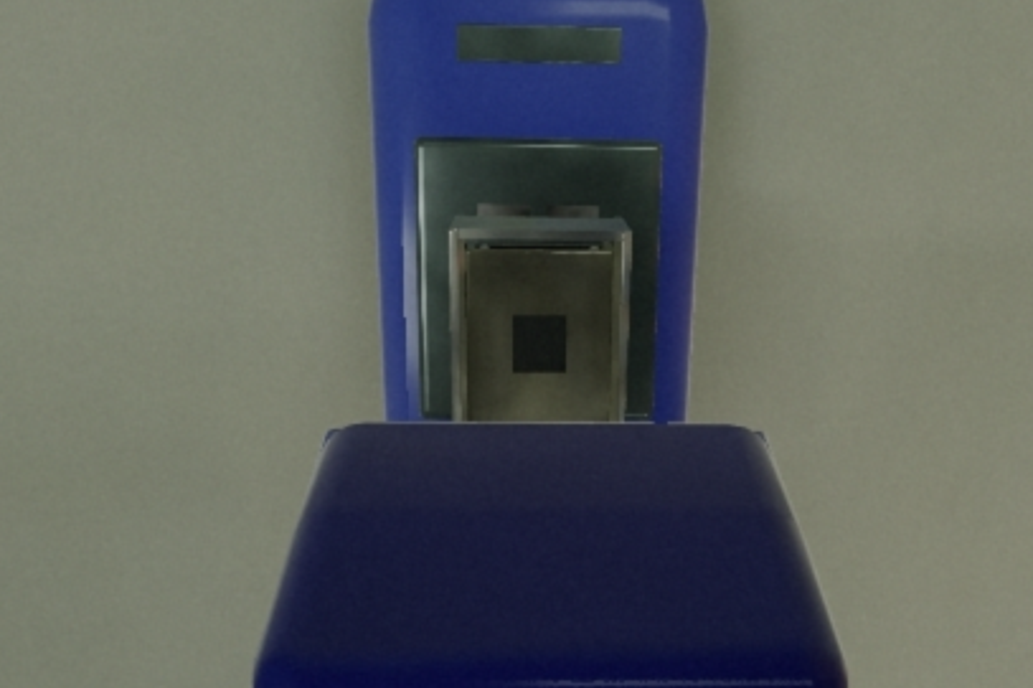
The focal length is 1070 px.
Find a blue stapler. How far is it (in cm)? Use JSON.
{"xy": [612, 641], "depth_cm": 3.7}
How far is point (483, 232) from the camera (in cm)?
8.6
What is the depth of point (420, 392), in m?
0.111
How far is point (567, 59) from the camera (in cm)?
10.4
